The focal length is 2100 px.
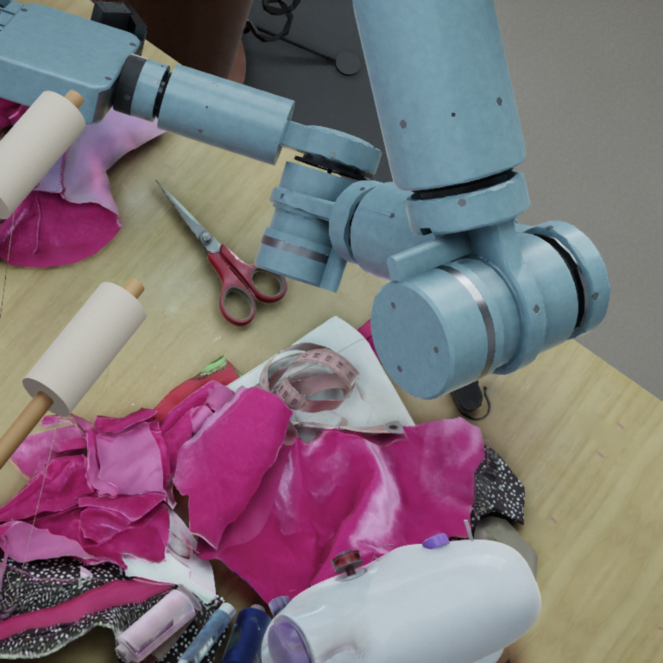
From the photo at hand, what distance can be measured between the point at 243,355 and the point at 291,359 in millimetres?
37

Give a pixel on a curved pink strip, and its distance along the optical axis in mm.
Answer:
(123, 590), 1484 mm

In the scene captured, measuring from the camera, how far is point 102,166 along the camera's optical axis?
5.351 ft

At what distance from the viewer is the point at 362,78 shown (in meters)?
2.278

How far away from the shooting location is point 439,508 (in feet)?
5.151

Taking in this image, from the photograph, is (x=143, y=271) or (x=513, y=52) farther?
(x=513, y=52)

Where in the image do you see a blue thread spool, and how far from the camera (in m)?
(202, 640), 1.479 m

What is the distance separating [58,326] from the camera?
1.590 m

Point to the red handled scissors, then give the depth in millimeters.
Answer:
(220,256), 1630 millimeters

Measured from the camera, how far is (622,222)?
2586 millimetres

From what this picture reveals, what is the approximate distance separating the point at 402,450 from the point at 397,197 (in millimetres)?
270

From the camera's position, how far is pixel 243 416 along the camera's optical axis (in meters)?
1.543

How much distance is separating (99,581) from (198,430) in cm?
14.3

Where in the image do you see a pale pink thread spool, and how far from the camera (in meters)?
[182, 609], 1.464 meters

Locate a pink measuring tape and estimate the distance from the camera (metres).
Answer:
(301, 389), 1.601 metres

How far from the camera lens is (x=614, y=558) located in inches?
63.35

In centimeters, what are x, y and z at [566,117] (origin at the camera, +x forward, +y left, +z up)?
(262.7, -29.5, 26.8)

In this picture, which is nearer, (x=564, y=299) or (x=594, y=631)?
(x=564, y=299)

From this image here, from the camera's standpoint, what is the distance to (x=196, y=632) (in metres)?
1.502

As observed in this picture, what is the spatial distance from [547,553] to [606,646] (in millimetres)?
82

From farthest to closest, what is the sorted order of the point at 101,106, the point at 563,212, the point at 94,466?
the point at 563,212
the point at 94,466
the point at 101,106

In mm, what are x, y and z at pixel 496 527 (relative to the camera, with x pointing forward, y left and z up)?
(1590, -125, -148)
